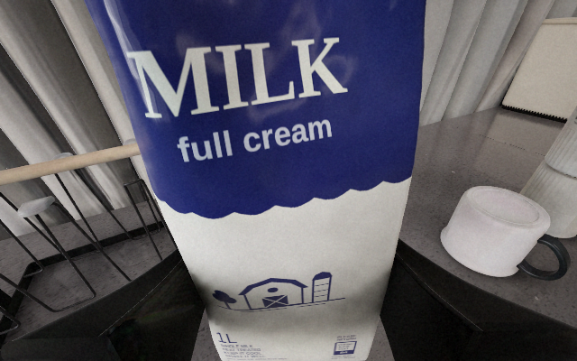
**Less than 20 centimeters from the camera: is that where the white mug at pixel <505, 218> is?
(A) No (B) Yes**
(A)

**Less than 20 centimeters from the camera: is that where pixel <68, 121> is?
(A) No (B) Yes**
(A)

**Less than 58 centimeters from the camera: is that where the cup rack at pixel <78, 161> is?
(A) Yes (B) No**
(A)

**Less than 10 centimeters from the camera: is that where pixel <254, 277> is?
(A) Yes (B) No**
(A)

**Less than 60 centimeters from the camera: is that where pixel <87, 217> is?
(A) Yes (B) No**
(A)

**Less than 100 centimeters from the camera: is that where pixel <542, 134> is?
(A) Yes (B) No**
(A)

